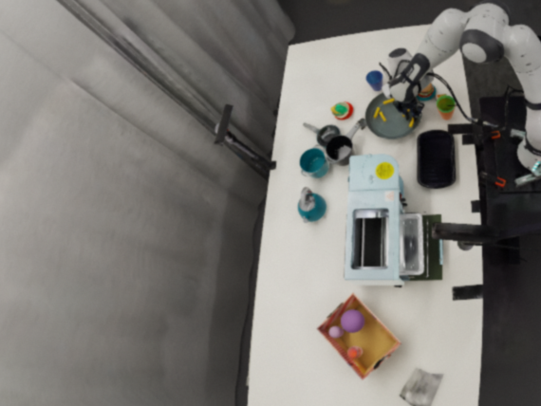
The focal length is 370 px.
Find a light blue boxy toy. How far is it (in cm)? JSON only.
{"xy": [372, 209], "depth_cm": 126.5}
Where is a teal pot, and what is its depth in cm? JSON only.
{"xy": [309, 162], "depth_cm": 162.9}
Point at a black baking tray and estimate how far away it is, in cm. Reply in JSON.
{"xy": [438, 156], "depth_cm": 145.0}
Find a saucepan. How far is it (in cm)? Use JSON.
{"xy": [344, 144], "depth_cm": 160.3}
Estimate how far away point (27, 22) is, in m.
0.873
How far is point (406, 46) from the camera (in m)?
1.693
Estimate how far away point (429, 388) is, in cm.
115.5
